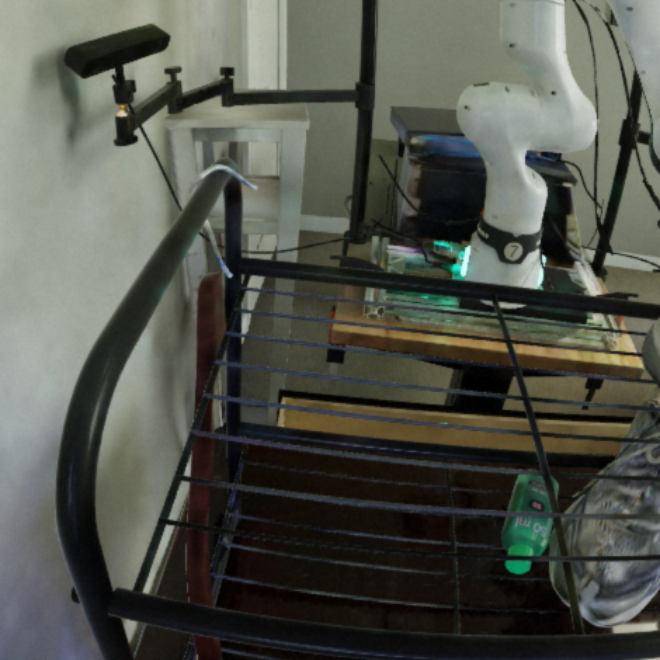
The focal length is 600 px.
What's the z-distance of the spot at pixel [226, 591] from the camera? Tell me briefly.
Answer:
Roughly 55.2 centimeters from the viewpoint.
Give me the range from the camera to the black shoe rack at [72, 539]. Tell me briefly.
Answer:
Depth: 17.6 centimeters.
please estimate depth for the spot at pixel [433, 537]
Tell me briefly.
Answer:
63.6 centimeters, roughly.
Say which is more distant from the camera: the spot at pixel [289, 530] or the spot at pixel [365, 128]. Answer in a sentence.
Answer:
The spot at pixel [365, 128] is farther.
What's the z-distance of the spot at pixel [621, 565] from the camera? Answer in a sentence.
Answer:
I'd estimate 39.3 centimeters.
Depth estimate for the spot at pixel [284, 96], please. Answer in a sentence.
Answer:
The depth is 110.7 centimeters.
